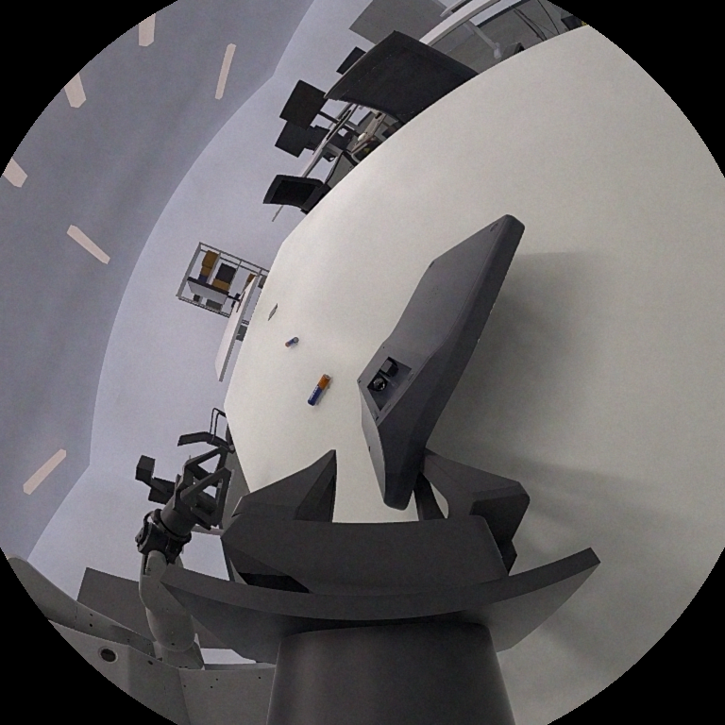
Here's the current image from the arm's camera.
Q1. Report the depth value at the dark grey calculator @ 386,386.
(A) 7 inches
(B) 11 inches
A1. (A) 7 inches

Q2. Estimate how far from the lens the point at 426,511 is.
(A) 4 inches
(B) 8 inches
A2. (A) 4 inches

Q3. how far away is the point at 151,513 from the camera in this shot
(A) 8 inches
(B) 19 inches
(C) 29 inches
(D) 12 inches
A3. (D) 12 inches

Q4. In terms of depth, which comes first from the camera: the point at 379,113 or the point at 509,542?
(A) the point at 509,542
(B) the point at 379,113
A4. (A) the point at 509,542

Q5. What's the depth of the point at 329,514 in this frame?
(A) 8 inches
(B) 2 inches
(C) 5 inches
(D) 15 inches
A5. (C) 5 inches

